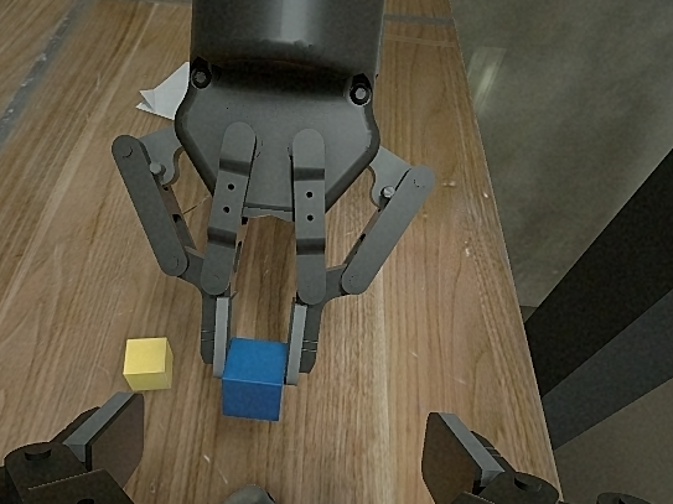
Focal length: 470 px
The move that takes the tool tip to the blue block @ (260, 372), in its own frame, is 0.011 m to the left, 0.002 m up and 0.050 m forward.
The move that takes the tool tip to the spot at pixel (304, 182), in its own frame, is 0.007 m to the right, 0.078 m up and 0.053 m forward.
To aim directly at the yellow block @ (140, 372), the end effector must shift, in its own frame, down.
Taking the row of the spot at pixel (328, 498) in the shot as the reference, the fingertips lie above it.
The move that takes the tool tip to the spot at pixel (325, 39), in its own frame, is 0.013 m to the right, 0.123 m up and 0.035 m forward.
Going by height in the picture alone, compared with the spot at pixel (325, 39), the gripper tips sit lower.
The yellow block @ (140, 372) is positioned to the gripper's left.
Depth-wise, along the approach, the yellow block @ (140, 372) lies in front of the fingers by 0.148 m.
